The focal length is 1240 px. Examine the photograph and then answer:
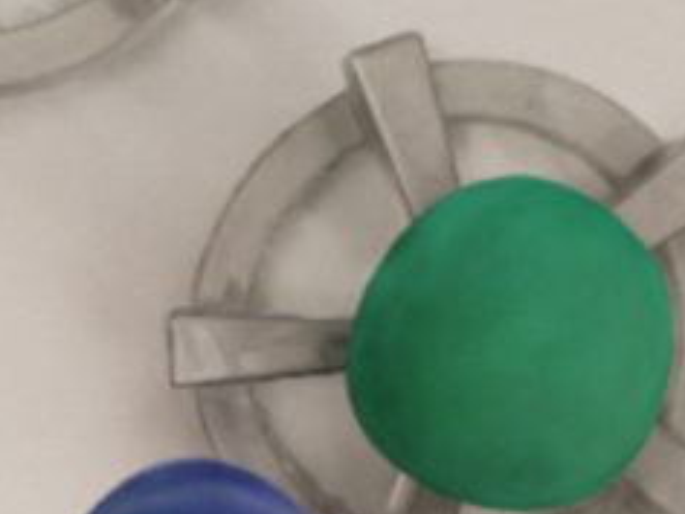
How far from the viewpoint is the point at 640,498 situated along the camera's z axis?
29.1 cm

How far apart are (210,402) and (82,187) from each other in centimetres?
6.0

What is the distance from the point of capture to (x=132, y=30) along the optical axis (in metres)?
0.287

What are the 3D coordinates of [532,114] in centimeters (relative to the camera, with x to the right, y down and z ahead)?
(4.4, -3.3, 30.0)

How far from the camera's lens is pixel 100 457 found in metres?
0.294

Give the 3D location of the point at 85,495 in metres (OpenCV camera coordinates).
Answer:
(-0.062, 0.058, 0.294)

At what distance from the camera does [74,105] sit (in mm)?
296

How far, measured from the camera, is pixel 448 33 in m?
0.309

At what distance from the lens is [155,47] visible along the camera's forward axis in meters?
0.299

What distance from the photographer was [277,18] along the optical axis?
304mm

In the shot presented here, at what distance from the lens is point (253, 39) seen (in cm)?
30.3

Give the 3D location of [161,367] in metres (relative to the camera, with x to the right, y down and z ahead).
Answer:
(-0.044, 0.027, 0.297)

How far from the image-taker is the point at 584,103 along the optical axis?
30.1 cm
